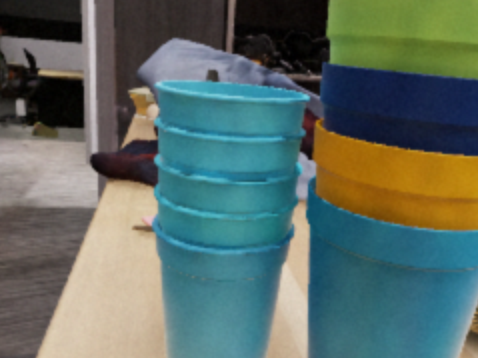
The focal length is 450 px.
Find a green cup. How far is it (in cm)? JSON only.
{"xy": [433, 21], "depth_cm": 14.8}
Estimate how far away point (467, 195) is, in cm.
16.4
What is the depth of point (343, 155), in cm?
17.6
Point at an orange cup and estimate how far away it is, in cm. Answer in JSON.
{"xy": [371, 191], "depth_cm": 17.3}
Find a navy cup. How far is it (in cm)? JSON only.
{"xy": [429, 101], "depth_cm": 15.4}
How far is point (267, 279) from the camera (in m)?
0.227
